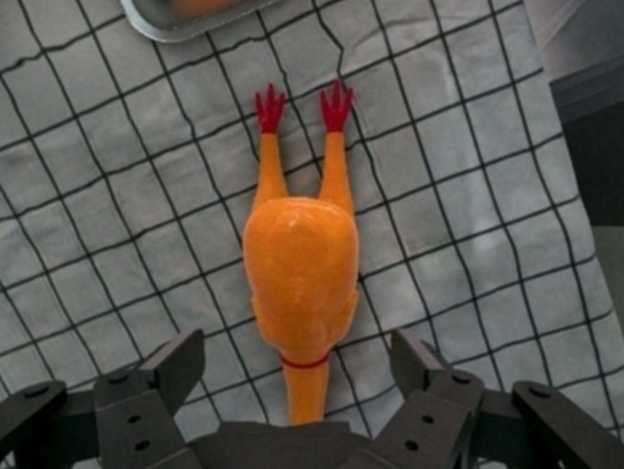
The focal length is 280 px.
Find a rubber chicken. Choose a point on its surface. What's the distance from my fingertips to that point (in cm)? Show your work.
Where the fingertips would meet: pixel (298, 345), depth ≈ 13.4 cm
Rubber chicken: pixel (301, 243), depth ≈ 14.5 cm
Forward = object depth − fingertip depth = 14.5 − 13.4 = 1.1 cm
Right of the fingertips ≈ 0.1 cm
Down from the fingertips ≈ -4.8 cm
Distance = √(forward² + right² + down²) = √(1.1² + 0.1² + (-4.8)²) = 4.9 cm
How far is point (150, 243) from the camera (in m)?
0.218
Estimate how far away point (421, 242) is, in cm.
21.6
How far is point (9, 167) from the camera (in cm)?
21.1
